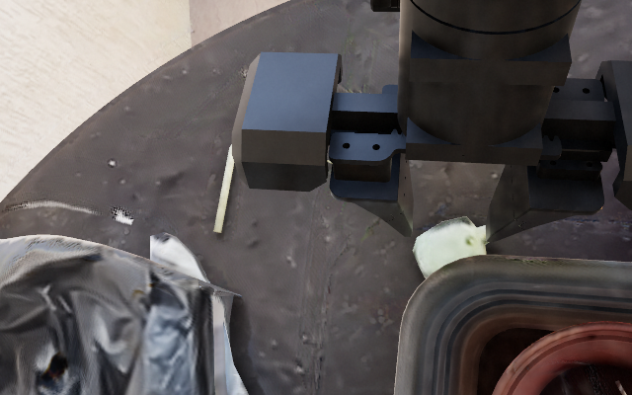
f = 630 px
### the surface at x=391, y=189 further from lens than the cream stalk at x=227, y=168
no

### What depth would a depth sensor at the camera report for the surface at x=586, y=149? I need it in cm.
about 24.8 cm

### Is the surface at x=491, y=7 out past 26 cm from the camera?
no

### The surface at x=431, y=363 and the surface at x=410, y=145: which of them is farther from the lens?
the surface at x=431, y=363

